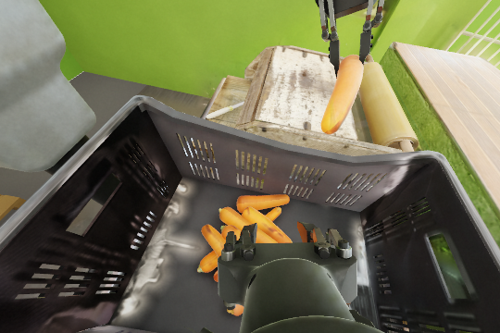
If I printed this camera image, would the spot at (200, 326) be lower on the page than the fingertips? yes
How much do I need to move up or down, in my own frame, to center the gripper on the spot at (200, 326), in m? down 0.232
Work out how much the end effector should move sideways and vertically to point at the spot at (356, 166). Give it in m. right 0.170; up 0.084
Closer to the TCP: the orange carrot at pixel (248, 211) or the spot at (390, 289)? orange carrot at pixel (248, 211)
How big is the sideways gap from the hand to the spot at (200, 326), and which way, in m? left 0.144
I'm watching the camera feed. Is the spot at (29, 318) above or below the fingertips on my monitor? below
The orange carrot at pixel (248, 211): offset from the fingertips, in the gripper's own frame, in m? left 0.058; down 0.022; forward 0.179
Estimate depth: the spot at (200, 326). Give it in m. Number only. 0.336
